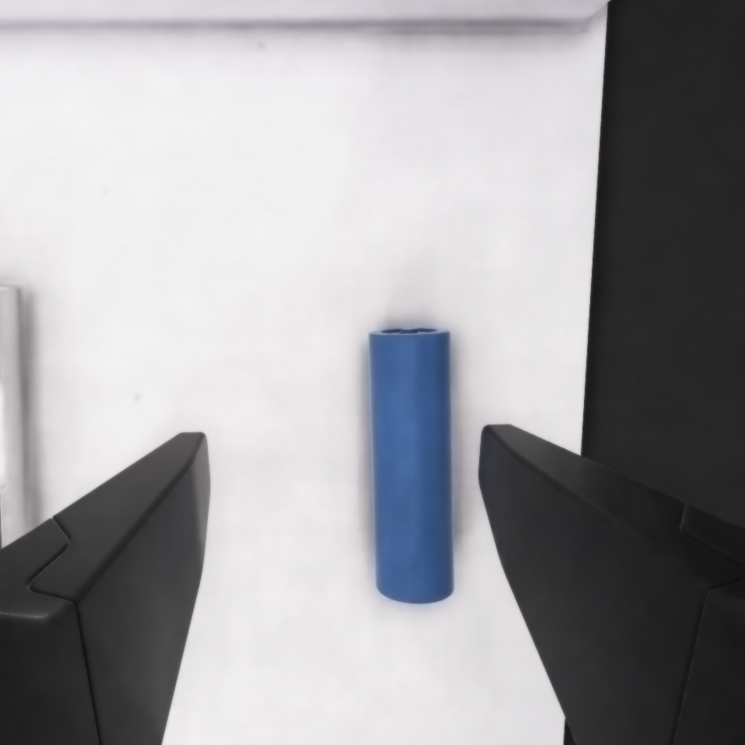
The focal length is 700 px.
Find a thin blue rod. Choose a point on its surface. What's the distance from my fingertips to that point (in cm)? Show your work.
Where the fingertips would meet: at (343, 460), depth ≈ 11.1 cm
Thin blue rod: at (408, 395), depth ≈ 12.2 cm
Forward = object depth - fingertip depth = 12.2 - 11.1 = 1.1 cm
Right of the fingertips ≈ 1.3 cm
Down from the fingertips ≈ -1.0 cm
Straight-line distance = √(forward² + right² + down²) = √(1.1² + 1.3² + (-1.0)²) = 2.0 cm
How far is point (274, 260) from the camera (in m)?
0.135
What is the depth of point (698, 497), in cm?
14.4
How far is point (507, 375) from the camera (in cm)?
13.6
